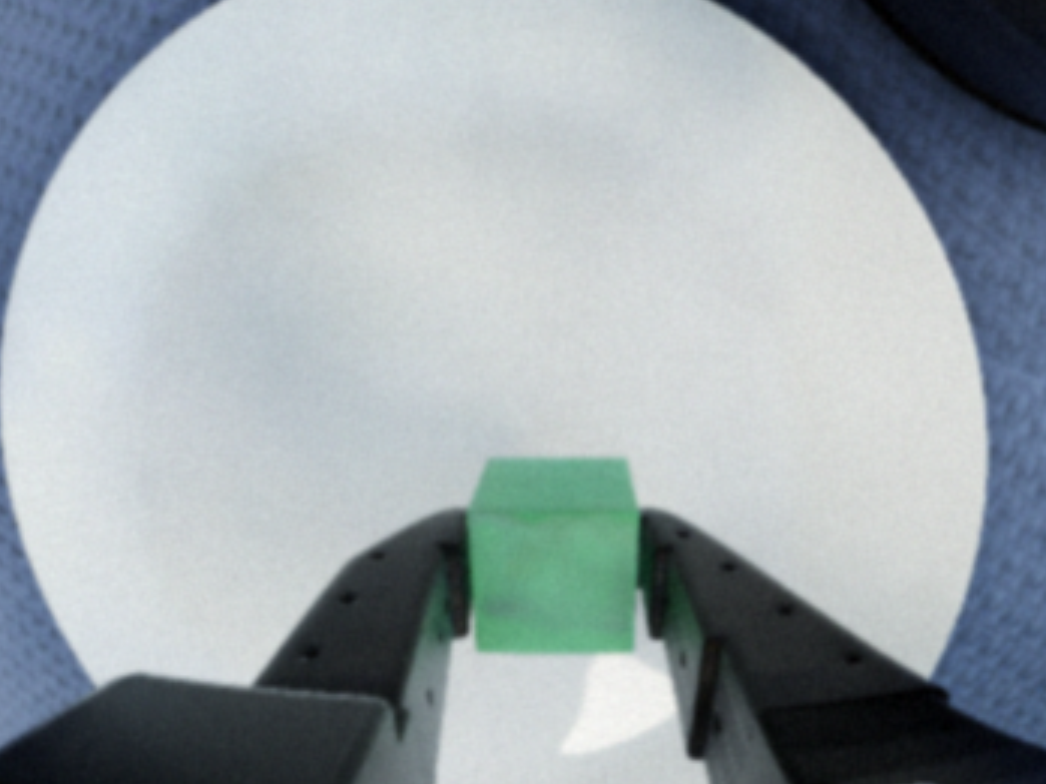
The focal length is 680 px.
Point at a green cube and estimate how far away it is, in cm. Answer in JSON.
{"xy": [566, 536], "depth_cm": 7.7}
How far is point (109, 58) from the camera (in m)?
0.135
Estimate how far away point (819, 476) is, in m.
0.139
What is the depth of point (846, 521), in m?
0.138
